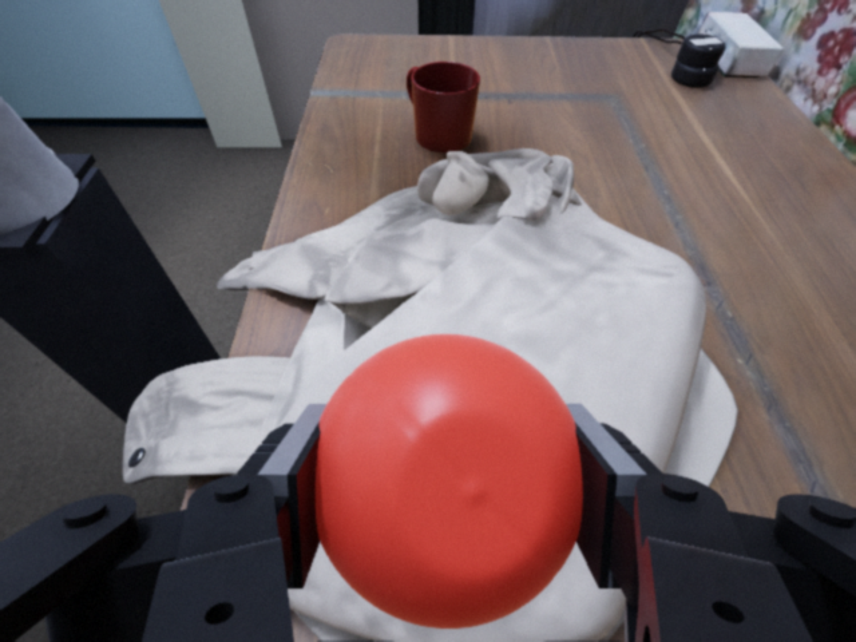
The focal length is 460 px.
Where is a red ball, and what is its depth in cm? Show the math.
Pixel: (495, 476)
Edges: (449, 334), (449, 628)
Size in pixels = 628 − 334 = 294 px
Real size ≈ 5.4 cm
Depth = focal length × real size ÷ size in pixels = 460 × 5.4 ÷ 294 = 8.4 cm
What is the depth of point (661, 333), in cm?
30.6
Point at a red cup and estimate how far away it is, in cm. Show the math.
Pixel: (439, 102)
Edges: (443, 61), (443, 152)
Size in pixels = 152 − 61 = 91 px
Real size ≈ 11.4 cm
Depth = focal length × real size ÷ size in pixels = 460 × 11.4 ÷ 91 = 57.6 cm
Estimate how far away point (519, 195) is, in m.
0.406
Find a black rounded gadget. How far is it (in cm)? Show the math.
Pixel: (696, 66)
Edges: (689, 86), (707, 35)
Size in pixels = √((707 − 689)² + (86 − 35)²) = 54 px
Real size ≈ 7.8 cm
Depth = focal length × real size ÷ size in pixels = 460 × 7.8 ÷ 54 = 66.4 cm
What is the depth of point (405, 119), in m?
0.661
